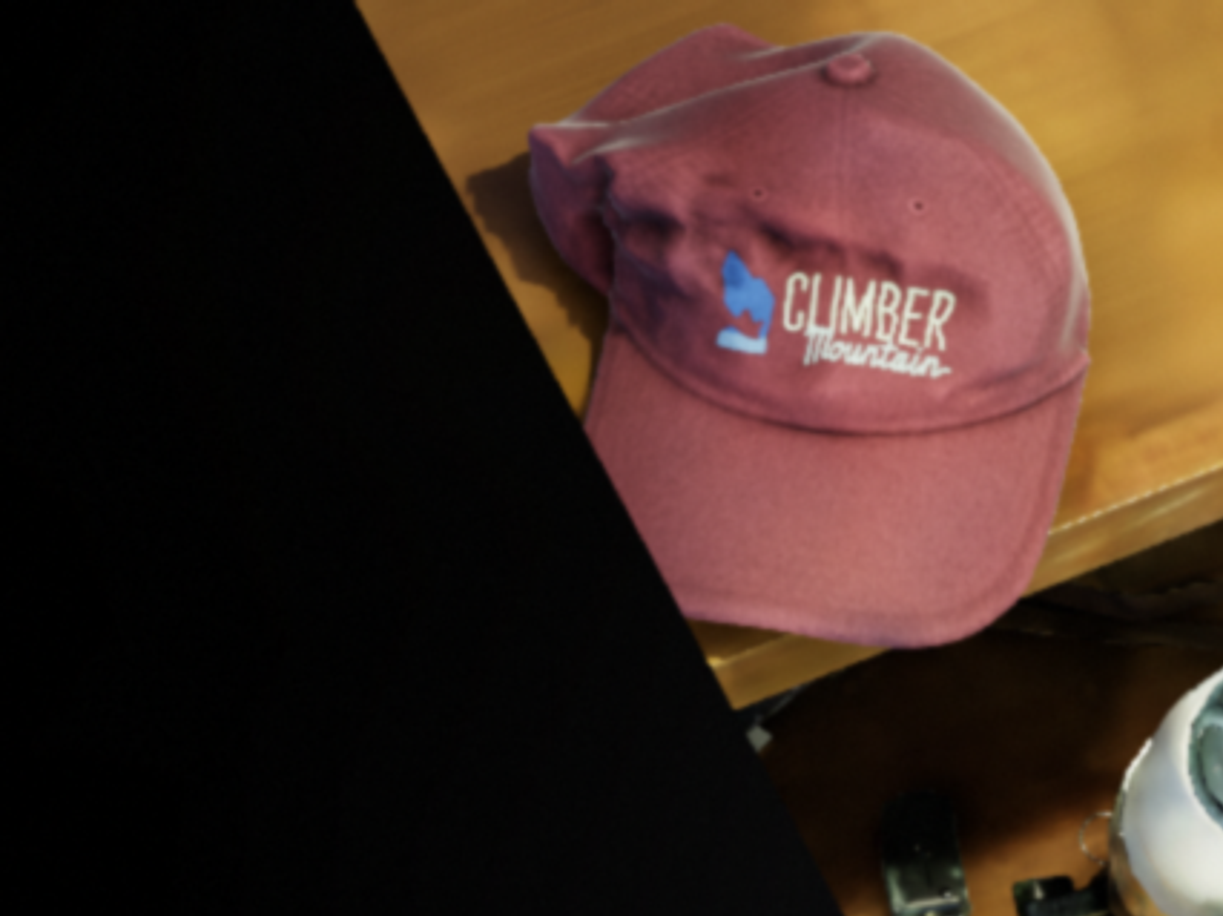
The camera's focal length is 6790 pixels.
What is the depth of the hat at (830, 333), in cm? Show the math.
Actual size ≈ 18.0 cm
Endpoints: (594, 386), (1087, 277)
Size in pixels = √((1087 - 594)² + (386 - 277)²) = 505 px
Depth = focal length · actual size / size in pixels = 6790 · 18.0 / 505 = 242.0 cm
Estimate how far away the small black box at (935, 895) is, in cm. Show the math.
Actual size ≈ 3.2 cm
Endpoints: (890, 905), (966, 890)
Size in pixels = √((966 - 890)² + (905 - 890)²) = 77 px
Depth = focal length · actual size / size in pixels = 6790 · 3.2 / 77 = 282.2 cm
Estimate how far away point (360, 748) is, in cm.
100.9
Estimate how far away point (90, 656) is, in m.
1.02
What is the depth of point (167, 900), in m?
0.99
